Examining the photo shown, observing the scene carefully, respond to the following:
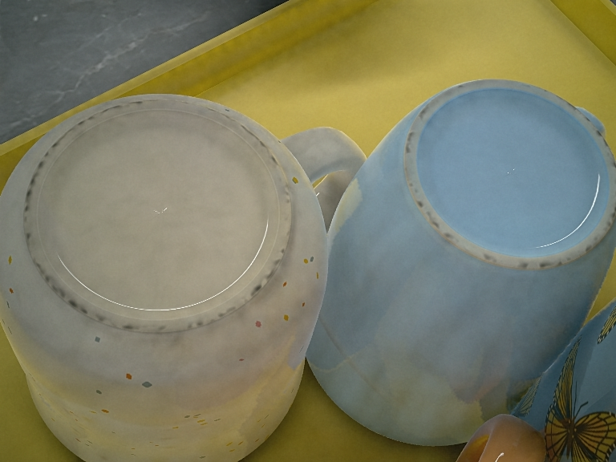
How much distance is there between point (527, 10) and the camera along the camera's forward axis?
0.400 metres

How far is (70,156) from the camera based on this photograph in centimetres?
23.8

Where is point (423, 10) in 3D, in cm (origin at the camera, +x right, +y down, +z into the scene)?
(4.8, -9.2, 39.4)

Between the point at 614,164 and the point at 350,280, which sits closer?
the point at 614,164

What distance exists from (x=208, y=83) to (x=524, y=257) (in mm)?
174

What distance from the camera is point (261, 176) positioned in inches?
9.49

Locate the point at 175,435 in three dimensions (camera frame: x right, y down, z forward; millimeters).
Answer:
(-35, 54, 250)

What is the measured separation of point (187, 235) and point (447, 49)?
19.2 centimetres

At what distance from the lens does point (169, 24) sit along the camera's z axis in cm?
38.1

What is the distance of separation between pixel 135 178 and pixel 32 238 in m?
0.030

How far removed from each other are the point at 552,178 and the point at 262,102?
0.152 meters

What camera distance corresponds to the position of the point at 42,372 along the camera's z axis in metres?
0.232

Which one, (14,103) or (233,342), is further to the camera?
(14,103)

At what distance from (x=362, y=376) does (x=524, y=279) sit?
77mm

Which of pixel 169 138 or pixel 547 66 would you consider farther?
pixel 547 66

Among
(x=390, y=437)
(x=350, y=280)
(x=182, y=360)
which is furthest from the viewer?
(x=390, y=437)

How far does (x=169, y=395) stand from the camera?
226 mm

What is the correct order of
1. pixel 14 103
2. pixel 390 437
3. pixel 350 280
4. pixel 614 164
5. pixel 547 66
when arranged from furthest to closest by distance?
pixel 547 66, pixel 14 103, pixel 390 437, pixel 350 280, pixel 614 164

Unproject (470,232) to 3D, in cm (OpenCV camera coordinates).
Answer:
(3.9, 0.0, 23.0)

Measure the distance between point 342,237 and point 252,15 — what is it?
15.6 centimetres

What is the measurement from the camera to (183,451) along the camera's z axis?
0.880ft

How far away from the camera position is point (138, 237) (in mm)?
230

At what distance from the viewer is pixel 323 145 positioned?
10.80 inches
